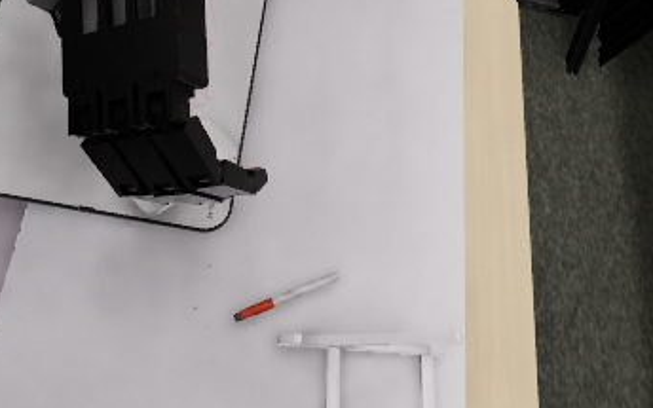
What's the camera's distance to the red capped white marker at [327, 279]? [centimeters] Approx. 58.5 centimeters.
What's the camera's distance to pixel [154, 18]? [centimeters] Approx. 37.0 centimeters.
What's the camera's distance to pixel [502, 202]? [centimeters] Approx. 72.1 centimeters.
